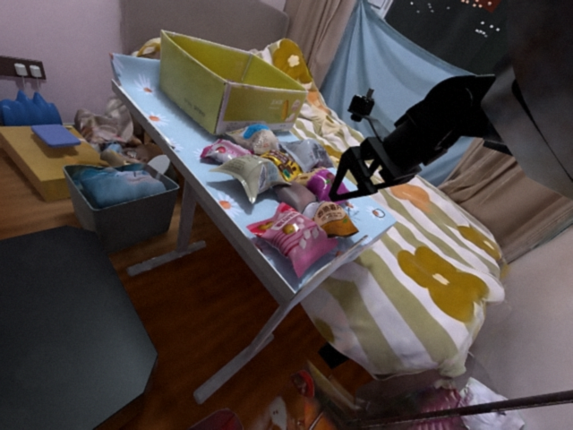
Query: Tell me the distance from the viewpoint to the grey white snack bag at (299, 152).
[A] 550 mm [B] 836 mm
Result: A
Query: Tell me the distance from the viewpoint to the beige snack bag at (249, 169).
[A] 412 mm [B] 1853 mm [C] 3928 mm [D] 874 mm
Result: A
Query: Tell me the distance from the viewpoint to the pink candy bag at (297, 234).
[A] 98 mm [B] 652 mm [C] 184 mm [D] 346 mm
Result: D
Query: Tell me the distance from the viewpoint to the yellow-green cardboard box at (179, 69).
[A] 352 mm [B] 809 mm [C] 533 mm
Result: C
Query: Tell me the distance from the viewpoint to pixel (232, 286).
[A] 624 mm [B] 341 mm [C] 1142 mm [D] 186 mm
Result: C
Query: Tell me the distance from the viewpoint to pixel (308, 174).
[A] 1045 mm [B] 501 mm [C] 240 mm [D] 2183 mm
Result: B
Query: How far into the scene is pixel (482, 386), counting from the camera?
[A] 666 mm [B] 383 mm [C] 220 mm [D] 127 mm
Result: A
